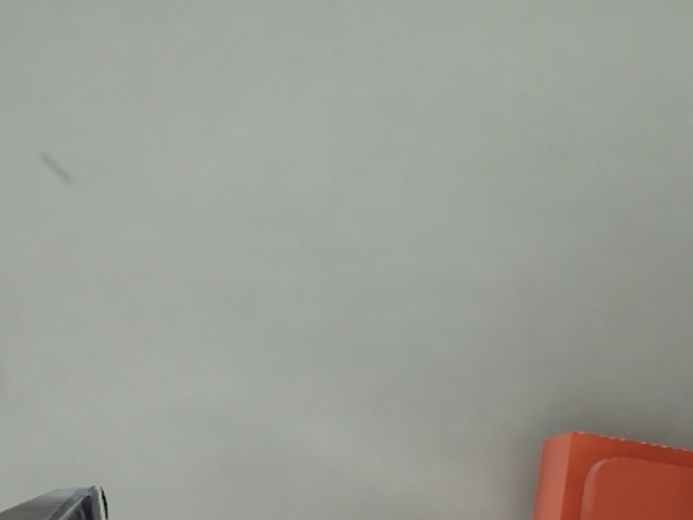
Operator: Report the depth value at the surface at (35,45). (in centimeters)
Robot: ~17.7 centimeters
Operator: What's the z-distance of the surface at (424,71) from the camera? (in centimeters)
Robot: ~17.7 centimeters
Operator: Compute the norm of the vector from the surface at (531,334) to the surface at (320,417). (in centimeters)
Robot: ~3.1 centimeters
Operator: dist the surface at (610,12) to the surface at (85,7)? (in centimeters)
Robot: ~7.4 centimeters
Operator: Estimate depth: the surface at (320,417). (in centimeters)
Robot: ~16.8 centimeters
